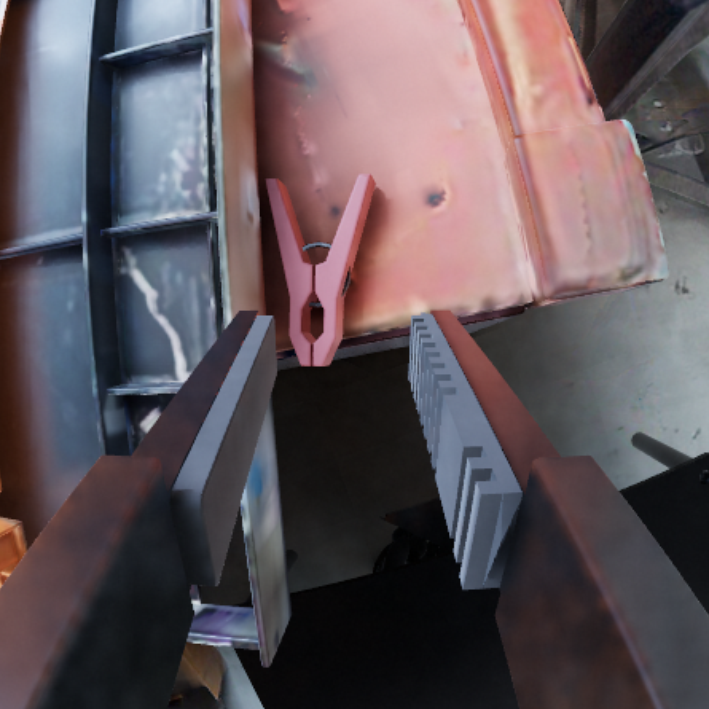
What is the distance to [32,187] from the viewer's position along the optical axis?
15.1 centimetres

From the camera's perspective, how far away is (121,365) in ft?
0.500

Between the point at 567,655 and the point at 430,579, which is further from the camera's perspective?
the point at 430,579

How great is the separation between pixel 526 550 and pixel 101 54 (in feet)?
0.572

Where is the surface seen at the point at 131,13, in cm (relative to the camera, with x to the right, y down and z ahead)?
(-7.3, -11.6, 14.2)

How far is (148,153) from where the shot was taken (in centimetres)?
14.6

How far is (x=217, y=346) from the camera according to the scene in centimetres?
7.7

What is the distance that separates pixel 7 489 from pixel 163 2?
0.181 meters

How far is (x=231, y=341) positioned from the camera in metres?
0.079

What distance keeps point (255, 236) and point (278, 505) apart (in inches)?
3.04

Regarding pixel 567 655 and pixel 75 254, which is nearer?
pixel 567 655

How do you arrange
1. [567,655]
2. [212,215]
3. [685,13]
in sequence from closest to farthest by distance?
[567,655]
[212,215]
[685,13]

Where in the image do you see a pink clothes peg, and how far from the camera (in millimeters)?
[297, 266], 141 millimeters

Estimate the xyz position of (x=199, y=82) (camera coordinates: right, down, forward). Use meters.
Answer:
(-0.046, -0.083, 0.143)

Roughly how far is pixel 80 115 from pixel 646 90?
558mm

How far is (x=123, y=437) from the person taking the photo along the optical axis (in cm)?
15.2

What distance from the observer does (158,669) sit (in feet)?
0.120

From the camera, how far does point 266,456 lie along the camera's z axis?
5.58 inches
